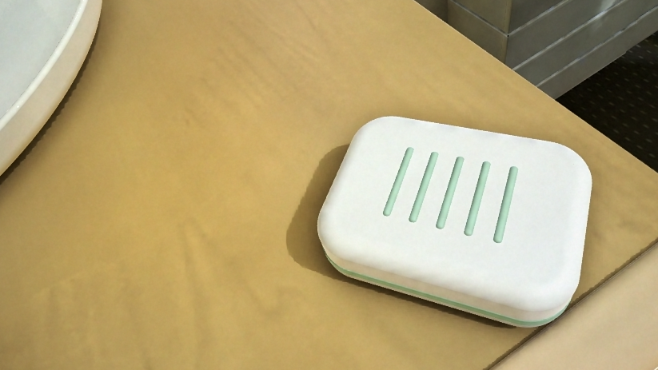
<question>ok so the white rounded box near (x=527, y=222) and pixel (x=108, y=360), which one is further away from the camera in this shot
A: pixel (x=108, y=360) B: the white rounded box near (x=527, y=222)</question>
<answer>A</answer>
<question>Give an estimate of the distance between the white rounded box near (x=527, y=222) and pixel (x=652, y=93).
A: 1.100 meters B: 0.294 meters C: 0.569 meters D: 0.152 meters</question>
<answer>A</answer>
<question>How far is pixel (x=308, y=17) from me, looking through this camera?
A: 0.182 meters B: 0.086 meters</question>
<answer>A</answer>
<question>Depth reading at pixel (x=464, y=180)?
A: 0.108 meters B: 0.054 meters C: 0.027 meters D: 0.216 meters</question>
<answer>A</answer>
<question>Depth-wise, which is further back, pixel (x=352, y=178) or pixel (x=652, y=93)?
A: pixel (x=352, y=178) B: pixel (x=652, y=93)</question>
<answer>B</answer>
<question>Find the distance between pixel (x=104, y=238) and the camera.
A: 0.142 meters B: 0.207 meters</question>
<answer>A</answer>
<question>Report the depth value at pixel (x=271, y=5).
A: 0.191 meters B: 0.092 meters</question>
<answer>A</answer>
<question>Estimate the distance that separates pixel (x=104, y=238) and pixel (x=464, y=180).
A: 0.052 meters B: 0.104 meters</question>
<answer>B</answer>
